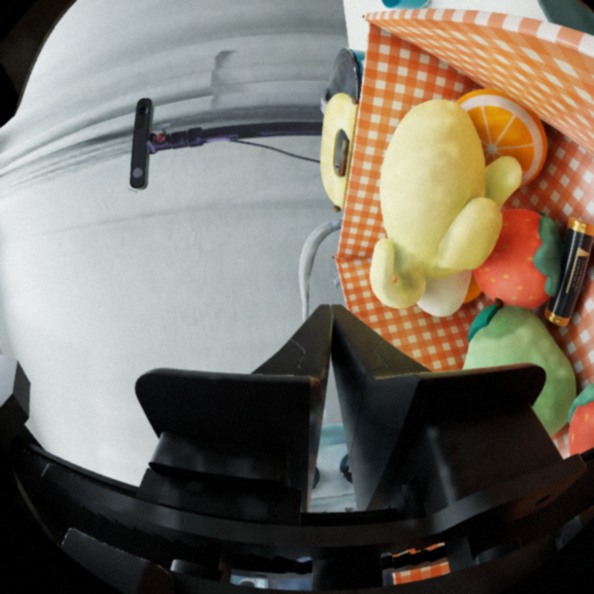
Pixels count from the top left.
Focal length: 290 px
**Question:** Depth to the spot at (x=257, y=282), please. (Unit: cm) Number only.
**Answer:** 93.2

**Question:** Estimate how far from the lens the yellow plush toy at pixel (x=445, y=233) is. (Unit: cm) Number only.
**Answer:** 11.2

**Question:** Of the spot at (x=340, y=473) and the spot at (x=347, y=432), which has the smaller depth?
**Answer:** spot at (x=347, y=432)

**Question:** What's the depth of the battery at pixel (x=579, y=243) in this frame? (Unit: cm) Number only.
**Answer:** 7.8

**Question:** Find the distance between the spot at (x=96, y=176) and the camera. (Unit: cm) Number only.
**Answer:** 78.8

**Question:** Compute the depth of the spot at (x=417, y=238) in camera coordinates. (Unit: cm) Number only.
**Answer:** 12.0

**Question:** So how far away from us is the spot at (x=199, y=25) in this picture? (Unit: cm) Number only.
**Answer:** 69.0

